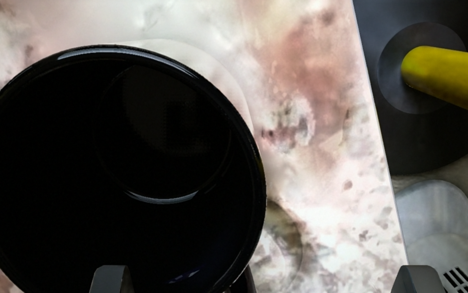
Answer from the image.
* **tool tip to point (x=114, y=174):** 130 millimeters
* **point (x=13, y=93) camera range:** 125 millimeters
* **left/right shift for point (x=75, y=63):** left 47 millimeters
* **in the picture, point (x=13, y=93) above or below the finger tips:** above
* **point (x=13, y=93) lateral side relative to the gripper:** left
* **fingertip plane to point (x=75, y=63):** 42 millimeters
